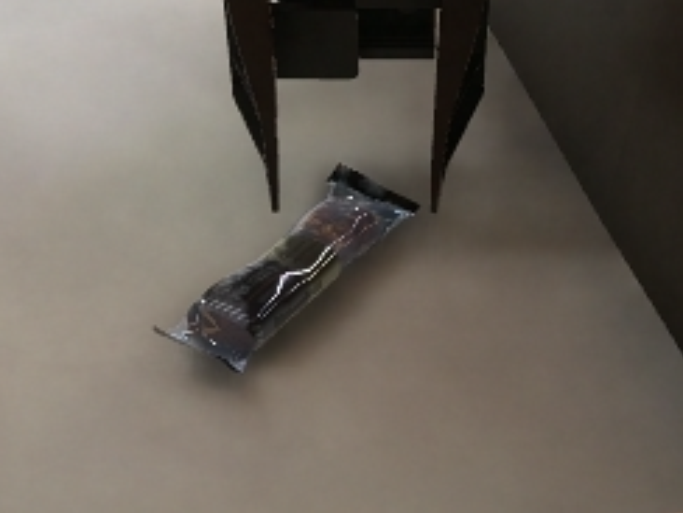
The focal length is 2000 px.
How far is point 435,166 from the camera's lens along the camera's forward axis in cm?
90.5

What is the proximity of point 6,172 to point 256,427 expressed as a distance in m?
0.23

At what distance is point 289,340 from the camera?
2.839 feet

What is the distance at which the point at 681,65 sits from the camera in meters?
0.82

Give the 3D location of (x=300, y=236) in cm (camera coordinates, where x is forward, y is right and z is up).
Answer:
(89.5, -1.8, 0.9)

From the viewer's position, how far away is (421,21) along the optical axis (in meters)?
0.96

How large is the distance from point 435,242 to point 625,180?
92mm

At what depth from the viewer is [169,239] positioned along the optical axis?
36.56 inches

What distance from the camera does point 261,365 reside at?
2.790 feet

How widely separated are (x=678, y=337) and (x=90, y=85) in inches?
13.97

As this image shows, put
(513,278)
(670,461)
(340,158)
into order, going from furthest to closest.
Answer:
(340,158) > (513,278) > (670,461)

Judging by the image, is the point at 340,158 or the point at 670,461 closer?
the point at 670,461

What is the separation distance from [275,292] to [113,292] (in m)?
0.08

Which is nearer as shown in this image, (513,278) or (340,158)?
(513,278)

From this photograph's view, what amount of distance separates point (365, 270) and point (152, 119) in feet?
0.56

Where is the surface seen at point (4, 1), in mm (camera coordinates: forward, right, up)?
(1124, -191, 144)

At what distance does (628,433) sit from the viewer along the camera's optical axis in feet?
2.68

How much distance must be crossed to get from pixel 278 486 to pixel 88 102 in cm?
31.7

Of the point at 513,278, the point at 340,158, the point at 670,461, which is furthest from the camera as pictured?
the point at 340,158

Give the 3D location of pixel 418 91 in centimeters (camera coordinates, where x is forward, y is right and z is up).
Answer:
(104.3, 4.0, 8.6)

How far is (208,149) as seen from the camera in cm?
99.4

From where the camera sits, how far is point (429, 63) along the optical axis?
3.501 feet
